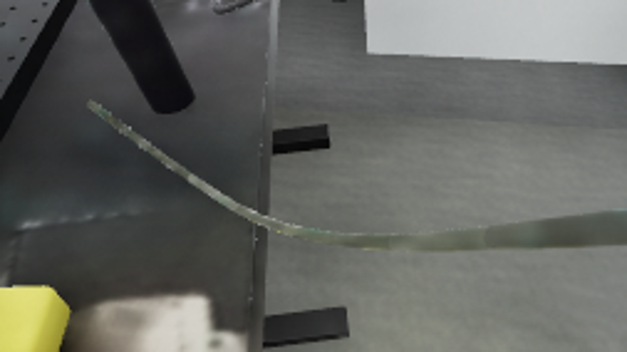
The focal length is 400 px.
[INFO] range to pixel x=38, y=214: 0.245 metres
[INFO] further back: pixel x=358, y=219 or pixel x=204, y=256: Pixel x=358, y=219
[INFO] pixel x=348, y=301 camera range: 0.981 metres
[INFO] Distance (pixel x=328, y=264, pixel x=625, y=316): 0.747 metres
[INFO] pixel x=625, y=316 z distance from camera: 0.828 metres
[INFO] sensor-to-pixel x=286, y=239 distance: 1.147 metres
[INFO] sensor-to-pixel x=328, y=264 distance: 1.067 metres
